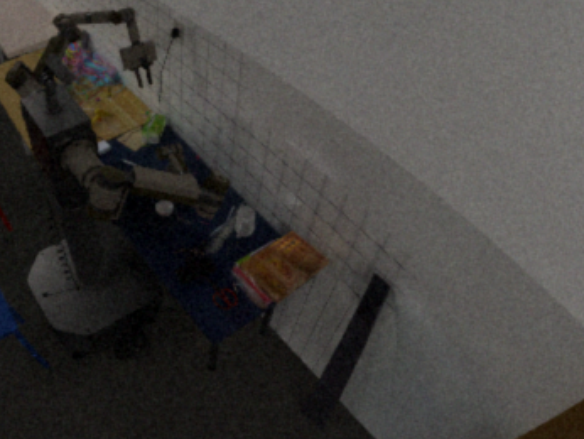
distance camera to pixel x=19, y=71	1.54 meters
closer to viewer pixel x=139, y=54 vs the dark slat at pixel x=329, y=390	Pixel x=139, y=54
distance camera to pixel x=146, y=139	2.28 meters
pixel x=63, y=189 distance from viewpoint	1.50 meters
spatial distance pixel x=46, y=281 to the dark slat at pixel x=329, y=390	1.47 meters
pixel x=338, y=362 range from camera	1.98 meters
